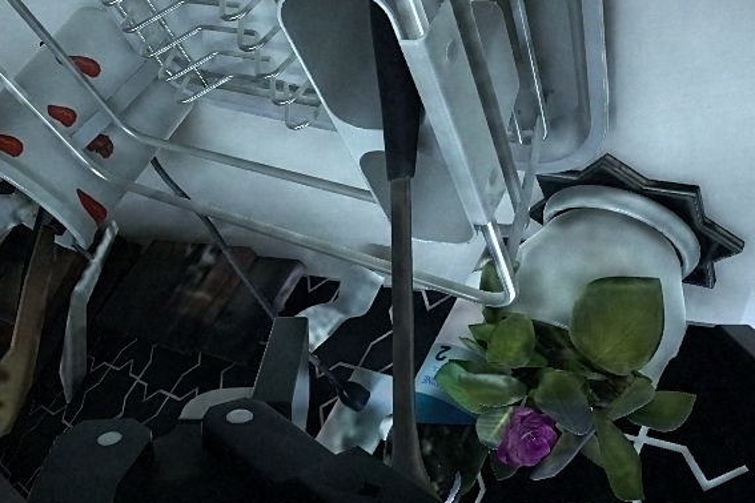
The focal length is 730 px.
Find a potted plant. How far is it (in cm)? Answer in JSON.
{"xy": [578, 270], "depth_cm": 43.0}
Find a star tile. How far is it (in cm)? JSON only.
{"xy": [615, 173], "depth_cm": 45.3}
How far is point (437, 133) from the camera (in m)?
0.285
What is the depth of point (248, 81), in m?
0.592
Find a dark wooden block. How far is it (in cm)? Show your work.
Pixel: (156, 290)
Opposite edges: (141, 339), (204, 243)
Span in pixels = √((204 - 141)² + (339 - 243)²) = 115 px
Real span ≈ 16.6 cm
Distance = focal length × real span / span in pixels = 730 × 16.6 / 115 = 105.4 cm
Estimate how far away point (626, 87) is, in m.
0.402
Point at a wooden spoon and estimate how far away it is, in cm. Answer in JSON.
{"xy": [32, 308], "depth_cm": 57.2}
